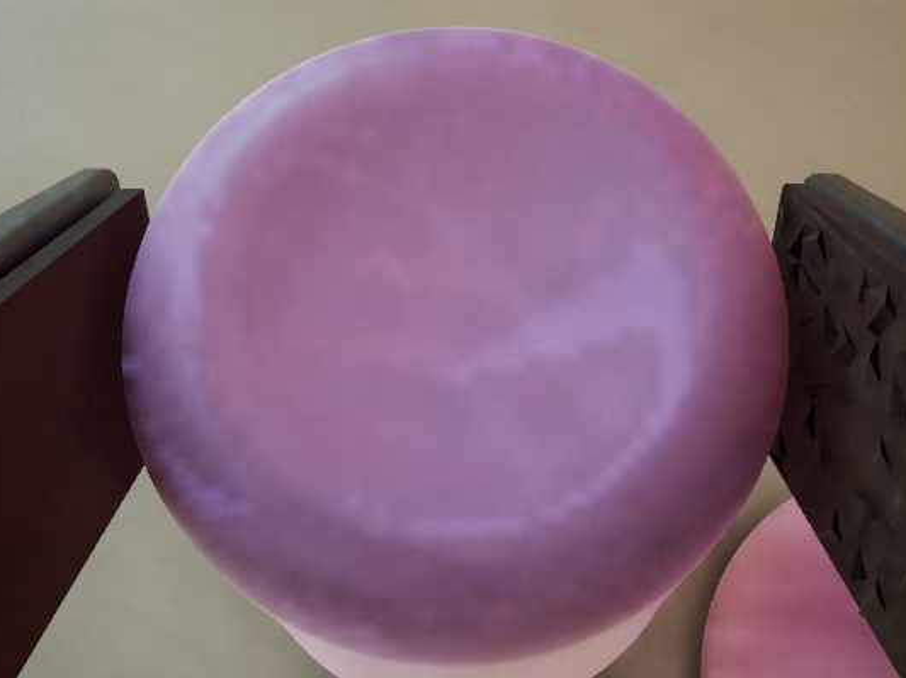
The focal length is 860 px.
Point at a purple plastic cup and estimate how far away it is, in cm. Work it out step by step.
Location: (573, 320)
Edge pixels: (238, 590), (674, 103)
Apparent size = √((674 − 238)² + (590 − 103)²) = 654 px
Physical size ≈ 5.1 cm
Distance from the camera = focal length × physical size ÷ apparent size = 860 × 5.1 ÷ 654 = 6.7 cm
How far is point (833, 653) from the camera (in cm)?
10.6
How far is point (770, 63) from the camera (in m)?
0.187
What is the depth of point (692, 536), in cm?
6.1
